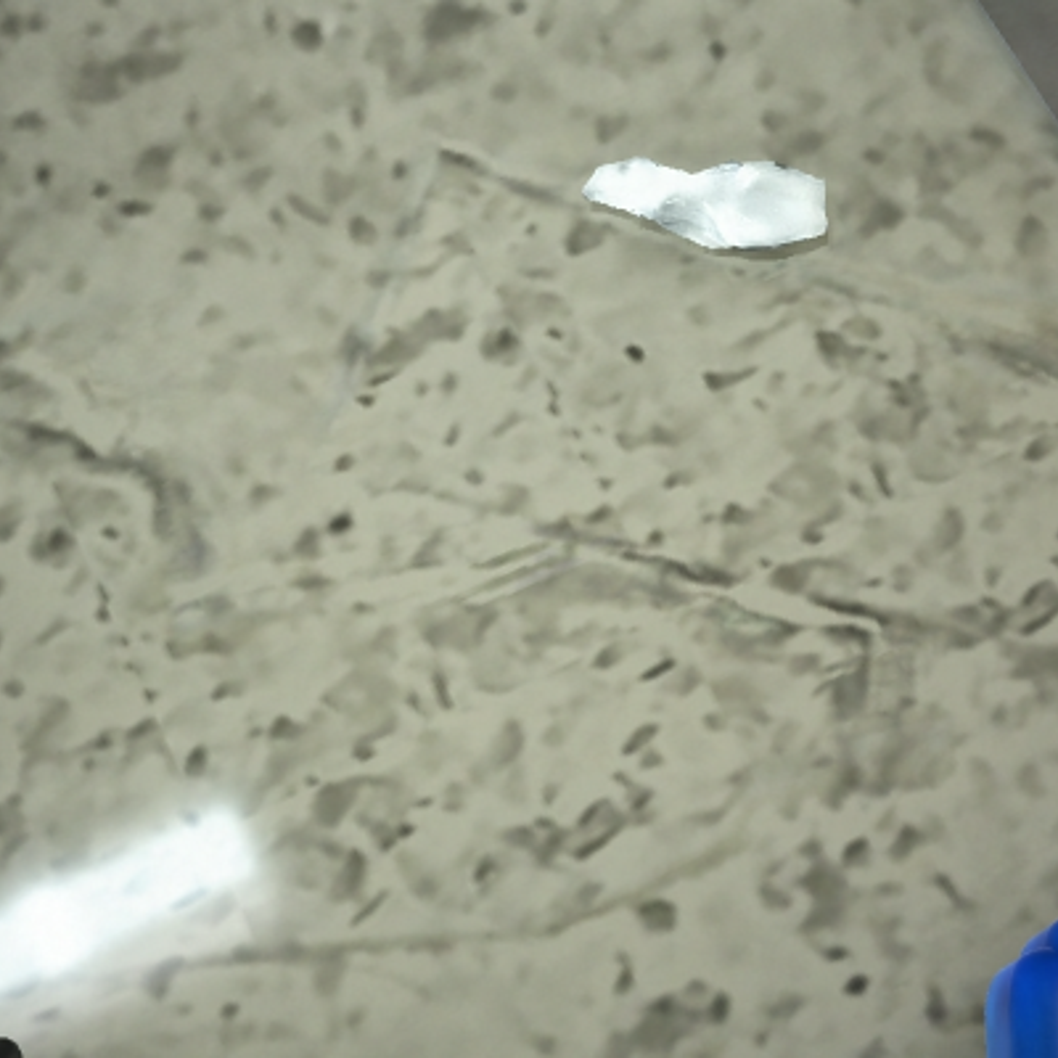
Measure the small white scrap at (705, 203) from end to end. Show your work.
Physical size ~ 2.6 cm
Edges: (584, 196), (825, 210)
Size in the image = sqrt((825 - 584)**2 + (210 - 196)**2) = 241 px
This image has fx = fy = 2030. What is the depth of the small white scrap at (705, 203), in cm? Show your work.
Distance = focal length * physical size / size in the image = 2030 * 2.6 / 241 = 21.9 cm
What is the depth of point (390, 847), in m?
0.195
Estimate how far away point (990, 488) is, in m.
0.209
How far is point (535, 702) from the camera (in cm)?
20.0
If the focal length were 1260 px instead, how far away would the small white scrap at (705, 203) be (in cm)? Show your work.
Distance = focal length * physical size / size in the image = 1260 * 2.6 / 241 = 13.6 cm
